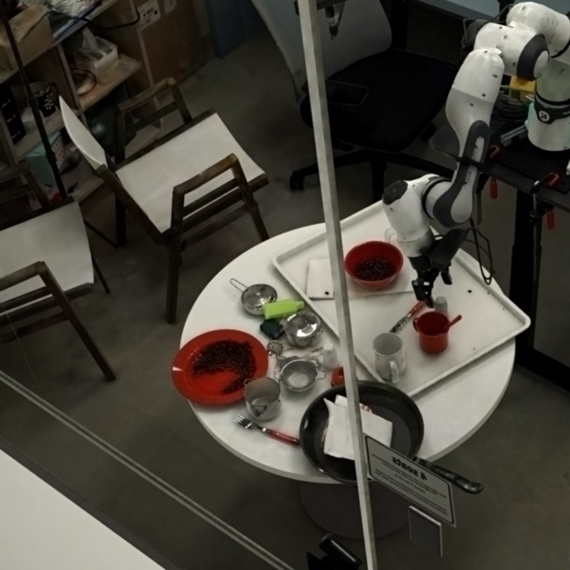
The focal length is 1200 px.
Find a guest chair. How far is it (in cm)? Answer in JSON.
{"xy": [195, 162], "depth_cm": 434.5}
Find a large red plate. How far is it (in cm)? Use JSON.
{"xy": [195, 392], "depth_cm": 315.7}
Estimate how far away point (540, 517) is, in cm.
364.6
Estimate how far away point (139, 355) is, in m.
4.24
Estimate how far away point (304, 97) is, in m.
4.43
